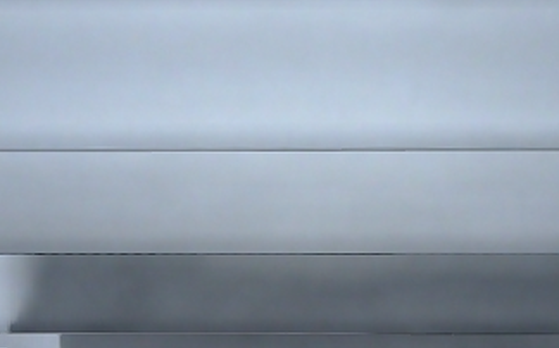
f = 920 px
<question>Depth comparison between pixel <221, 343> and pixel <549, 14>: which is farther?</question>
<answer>Pixel <221, 343></answer>
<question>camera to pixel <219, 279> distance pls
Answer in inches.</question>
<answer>Roughly 3.9 inches</answer>
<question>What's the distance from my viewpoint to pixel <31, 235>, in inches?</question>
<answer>Roughly 3.4 inches</answer>
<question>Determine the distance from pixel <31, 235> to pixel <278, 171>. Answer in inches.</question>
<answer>Roughly 0.9 inches</answer>
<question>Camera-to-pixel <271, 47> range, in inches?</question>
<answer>Roughly 2.8 inches</answer>
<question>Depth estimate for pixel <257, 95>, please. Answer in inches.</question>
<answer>Roughly 2.8 inches</answer>
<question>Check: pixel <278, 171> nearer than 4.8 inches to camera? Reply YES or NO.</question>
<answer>YES</answer>
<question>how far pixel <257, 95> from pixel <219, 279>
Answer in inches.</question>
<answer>Roughly 1.3 inches</answer>
